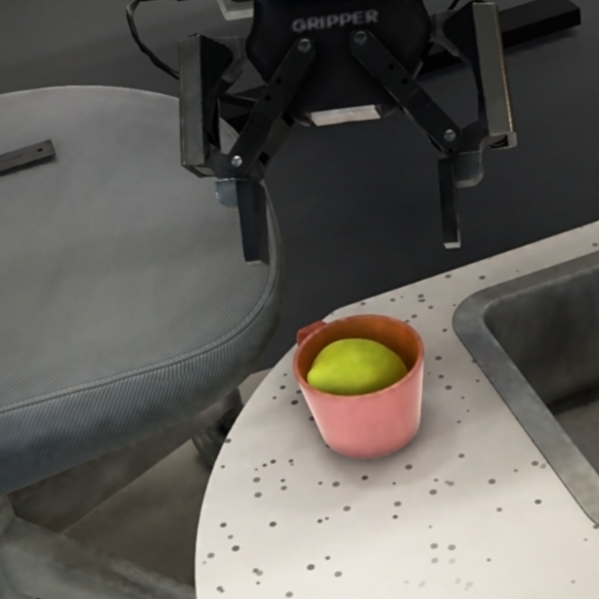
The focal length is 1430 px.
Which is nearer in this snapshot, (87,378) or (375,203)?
(87,378)

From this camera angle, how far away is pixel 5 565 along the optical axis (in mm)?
1182

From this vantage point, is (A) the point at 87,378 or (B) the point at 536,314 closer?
(B) the point at 536,314

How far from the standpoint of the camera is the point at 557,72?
2024 mm

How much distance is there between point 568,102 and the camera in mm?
1952

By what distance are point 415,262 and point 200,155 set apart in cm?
110.5

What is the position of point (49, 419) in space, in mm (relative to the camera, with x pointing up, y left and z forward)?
(-72, 151, 867)

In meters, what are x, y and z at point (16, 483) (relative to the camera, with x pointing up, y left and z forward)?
(-0.112, 0.173, 0.878)

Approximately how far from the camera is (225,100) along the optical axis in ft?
2.35

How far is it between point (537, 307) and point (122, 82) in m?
1.60

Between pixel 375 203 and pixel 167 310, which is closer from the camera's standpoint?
pixel 167 310

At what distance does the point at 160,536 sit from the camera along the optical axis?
1.42 meters

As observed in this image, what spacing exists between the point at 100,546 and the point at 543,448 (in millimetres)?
872

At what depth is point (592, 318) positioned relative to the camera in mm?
727

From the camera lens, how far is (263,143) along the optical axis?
24.35 inches

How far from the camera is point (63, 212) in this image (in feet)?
3.42

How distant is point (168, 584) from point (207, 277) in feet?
1.02
